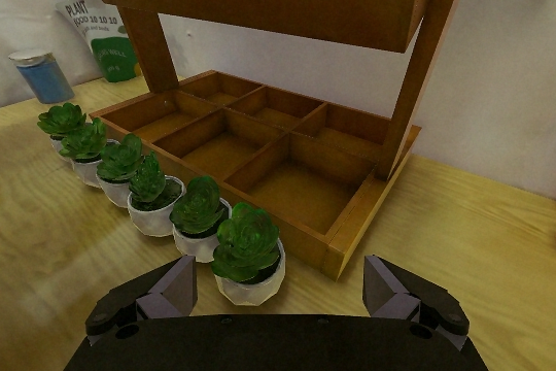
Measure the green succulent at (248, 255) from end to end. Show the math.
True size ≈ 8.1 cm
Opposite edges: (248, 204), (248, 304)
Size in pixels = 304 - 204 = 100 px
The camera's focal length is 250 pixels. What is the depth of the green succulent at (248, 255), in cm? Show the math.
Distance = focal length · true size / size in pixels = 250 · 8.1 / 100 = 20.2 cm
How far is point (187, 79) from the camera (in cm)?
49.5
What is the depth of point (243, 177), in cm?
30.2
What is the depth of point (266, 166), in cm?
33.6
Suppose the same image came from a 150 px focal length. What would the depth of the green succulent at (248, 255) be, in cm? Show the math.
Distance = focal length · true size / size in pixels = 150 · 8.1 / 100 = 12.2 cm
